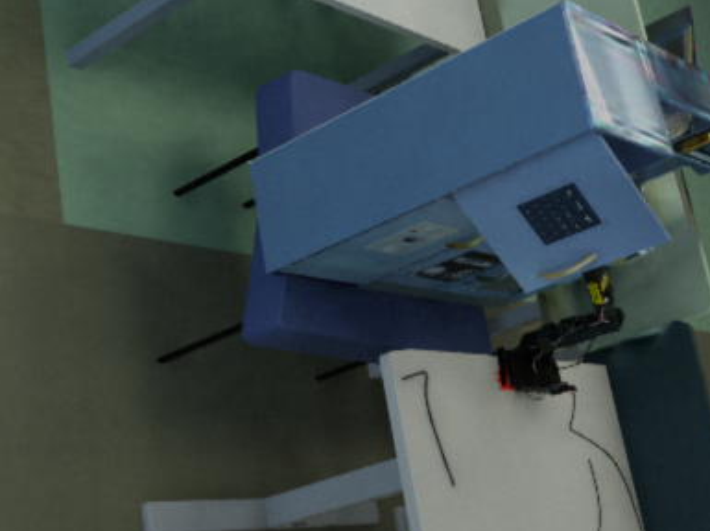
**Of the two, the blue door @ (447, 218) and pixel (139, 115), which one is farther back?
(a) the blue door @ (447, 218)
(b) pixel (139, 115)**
b

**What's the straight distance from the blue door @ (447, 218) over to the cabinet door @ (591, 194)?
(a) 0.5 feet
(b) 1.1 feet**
b

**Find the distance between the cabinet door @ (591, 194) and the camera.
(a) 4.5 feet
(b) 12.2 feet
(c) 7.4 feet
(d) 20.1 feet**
c

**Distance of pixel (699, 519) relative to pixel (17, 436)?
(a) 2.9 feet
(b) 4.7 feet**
b

